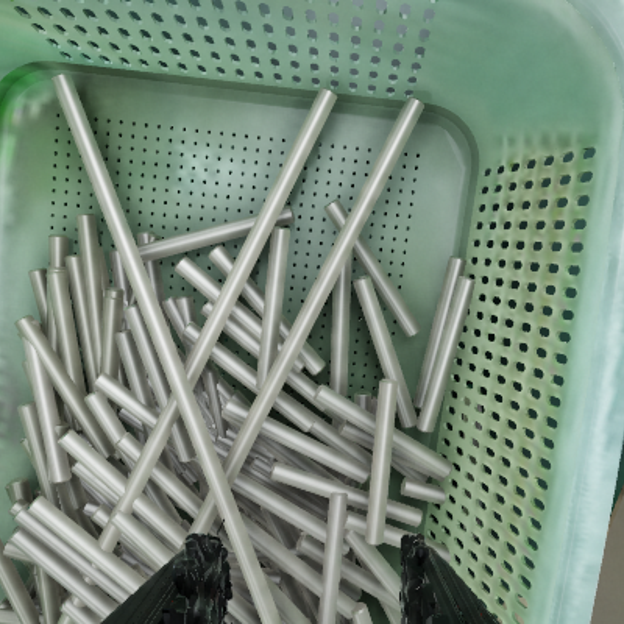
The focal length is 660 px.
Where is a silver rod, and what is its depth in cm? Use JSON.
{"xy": [295, 166], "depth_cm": 20.7}
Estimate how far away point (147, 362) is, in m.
0.213
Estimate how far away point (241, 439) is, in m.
0.215
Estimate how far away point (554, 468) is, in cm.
17.8
